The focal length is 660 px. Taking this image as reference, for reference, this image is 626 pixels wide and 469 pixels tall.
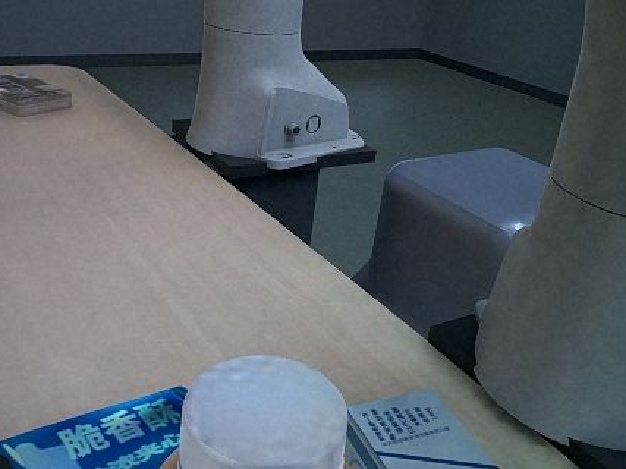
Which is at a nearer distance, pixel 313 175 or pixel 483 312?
pixel 483 312

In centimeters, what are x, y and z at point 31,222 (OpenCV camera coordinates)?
(-24.8, -1.1, 57.9)

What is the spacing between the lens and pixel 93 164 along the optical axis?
0.712 metres

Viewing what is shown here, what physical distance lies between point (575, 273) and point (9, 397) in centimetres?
33.2

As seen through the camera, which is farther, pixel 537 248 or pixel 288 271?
pixel 288 271

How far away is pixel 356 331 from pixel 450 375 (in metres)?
0.075

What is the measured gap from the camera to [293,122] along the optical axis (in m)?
0.760

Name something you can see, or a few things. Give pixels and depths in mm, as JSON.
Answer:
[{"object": "brown package", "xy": [38, 95], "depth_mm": 836}]

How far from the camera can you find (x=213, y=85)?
738mm

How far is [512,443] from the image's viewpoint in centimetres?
39.6

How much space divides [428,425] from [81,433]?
0.171m

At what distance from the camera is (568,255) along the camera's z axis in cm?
37.2

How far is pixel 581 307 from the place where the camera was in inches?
14.61

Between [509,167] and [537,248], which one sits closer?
[537,248]

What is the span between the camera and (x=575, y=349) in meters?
0.378

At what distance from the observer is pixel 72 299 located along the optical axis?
1.570ft

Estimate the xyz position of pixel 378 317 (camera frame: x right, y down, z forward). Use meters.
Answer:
(0.051, 0.063, 0.504)

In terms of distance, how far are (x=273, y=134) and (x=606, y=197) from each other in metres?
0.458
